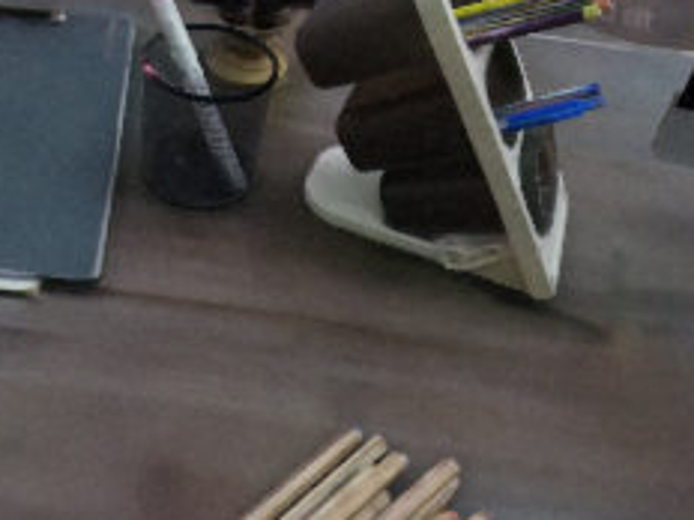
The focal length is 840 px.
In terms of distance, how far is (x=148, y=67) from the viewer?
50.3 cm

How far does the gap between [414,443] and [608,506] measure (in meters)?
0.102

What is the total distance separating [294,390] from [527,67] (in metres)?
0.434

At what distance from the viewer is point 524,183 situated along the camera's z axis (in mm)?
525

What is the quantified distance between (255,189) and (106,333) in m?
0.166

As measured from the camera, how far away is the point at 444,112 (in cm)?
50.4

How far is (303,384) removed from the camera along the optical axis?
0.483m

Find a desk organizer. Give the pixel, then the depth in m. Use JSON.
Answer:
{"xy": [507, 189], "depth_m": 0.515}

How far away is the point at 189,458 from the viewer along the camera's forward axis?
0.433 metres

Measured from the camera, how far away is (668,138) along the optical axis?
580mm

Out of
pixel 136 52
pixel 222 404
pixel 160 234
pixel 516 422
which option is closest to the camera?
pixel 222 404

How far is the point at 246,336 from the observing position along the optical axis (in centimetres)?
49.7

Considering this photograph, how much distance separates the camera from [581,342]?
555 mm

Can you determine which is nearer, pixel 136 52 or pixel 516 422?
pixel 516 422

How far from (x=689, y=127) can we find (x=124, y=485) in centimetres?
41.3

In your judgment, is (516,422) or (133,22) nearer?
(516,422)

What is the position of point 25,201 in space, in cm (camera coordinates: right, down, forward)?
(-21.0, -3.8, 51.8)

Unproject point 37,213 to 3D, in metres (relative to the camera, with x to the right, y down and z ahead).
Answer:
(-0.200, -0.029, 0.514)

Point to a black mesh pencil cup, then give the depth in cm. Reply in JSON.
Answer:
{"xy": [180, 153], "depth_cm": 53.0}
